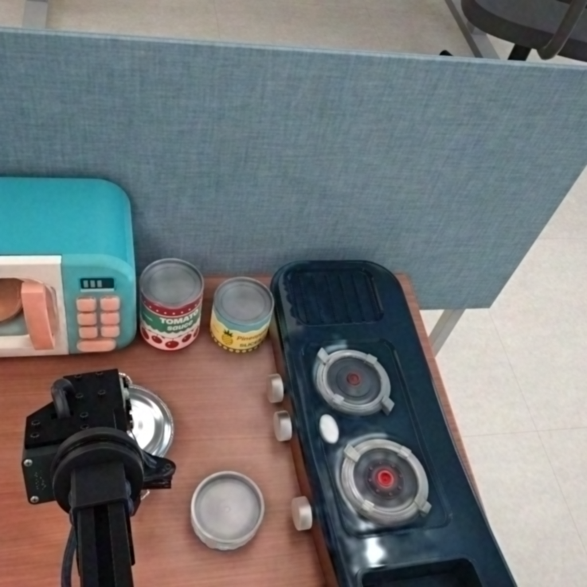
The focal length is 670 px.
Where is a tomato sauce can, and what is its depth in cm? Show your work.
Pixel: (171, 300)
Opposite edges: (171, 258), (171, 351)
Size in the image = 351 - 258 = 93 px
True size ~ 10.1 cm
Distance from the camera = focal length * true size / size in the image = 670 * 10.1 / 93 = 72.8 cm
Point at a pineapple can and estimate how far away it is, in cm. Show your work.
Pixel: (246, 309)
Opposite edges: (237, 353), (246, 277)
Size in the image = sqrt((246 - 237)**2 + (353 - 277)**2) = 77 px
True size ~ 8.4 cm
Distance from the camera = focal length * true size / size in the image = 670 * 8.4 / 77 = 73.1 cm
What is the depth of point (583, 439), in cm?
156.6
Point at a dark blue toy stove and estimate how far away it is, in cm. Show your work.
Pixel: (335, 314)
Opposite edges: (294, 466), (443, 409)
Size in the image = sqrt((443 - 294)**2 + (466 - 409)**2) = 160 px
True size ~ 16.5 cm
Distance from the camera = focal length * true size / size in the image = 670 * 16.5 / 160 = 69.1 cm
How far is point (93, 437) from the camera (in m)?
0.33
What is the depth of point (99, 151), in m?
0.64
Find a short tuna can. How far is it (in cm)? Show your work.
Pixel: (228, 501)
Opposite edges: (227, 471), (227, 552)
Size in the image = 552 - 471 = 81 px
True size ~ 7.0 cm
Distance from the camera = focal length * true size / size in the image = 670 * 7.0 / 81 = 57.9 cm
